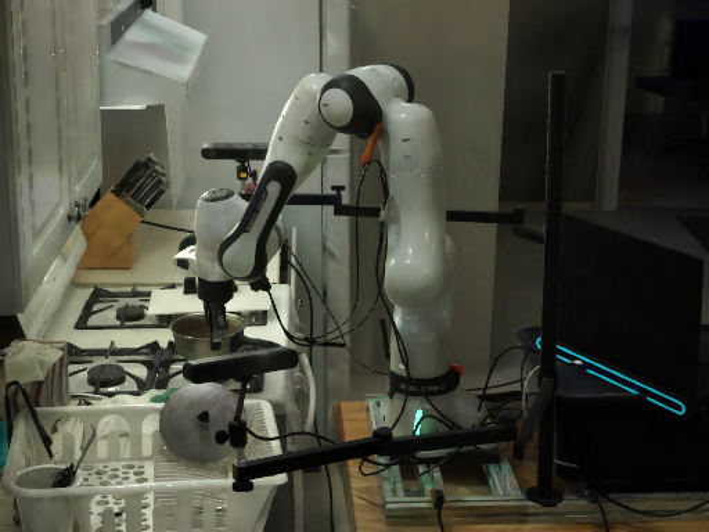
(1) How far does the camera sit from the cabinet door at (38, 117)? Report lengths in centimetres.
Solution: 188 cm.
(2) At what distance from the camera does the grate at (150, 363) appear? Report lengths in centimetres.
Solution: 284 cm.
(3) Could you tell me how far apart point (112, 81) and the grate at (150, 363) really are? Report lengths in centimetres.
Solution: 66 cm.
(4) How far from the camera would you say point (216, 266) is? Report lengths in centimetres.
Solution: 259 cm.
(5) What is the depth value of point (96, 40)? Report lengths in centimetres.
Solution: 242 cm.
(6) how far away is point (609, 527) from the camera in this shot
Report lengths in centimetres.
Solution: 227 cm.
